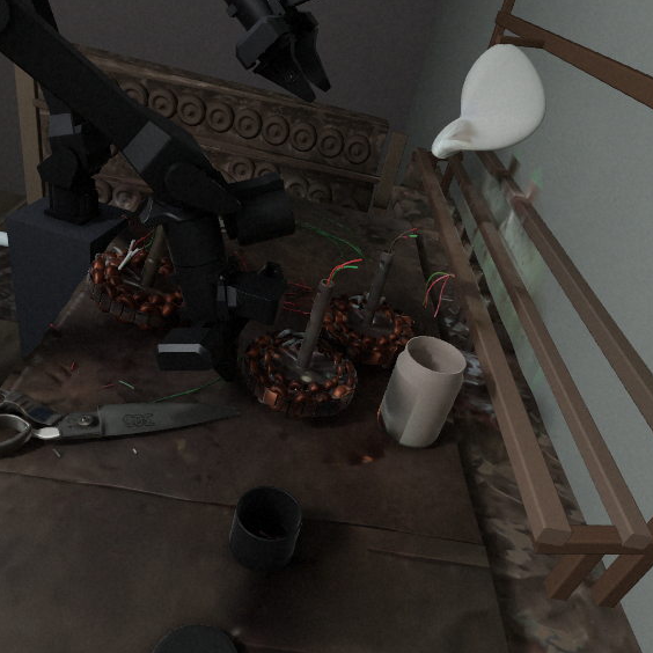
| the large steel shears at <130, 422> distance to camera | 58.4 cm |
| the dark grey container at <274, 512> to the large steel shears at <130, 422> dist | 18.2 cm |
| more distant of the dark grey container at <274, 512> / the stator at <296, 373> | the stator |
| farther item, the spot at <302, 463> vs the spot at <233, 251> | the spot at <233, 251> |
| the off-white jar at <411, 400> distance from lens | 61.8 cm |
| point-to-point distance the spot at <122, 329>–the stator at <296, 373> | 23.8 cm |
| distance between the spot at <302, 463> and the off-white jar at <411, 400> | 13.6 cm |
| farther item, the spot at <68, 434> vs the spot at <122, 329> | the spot at <122, 329> |
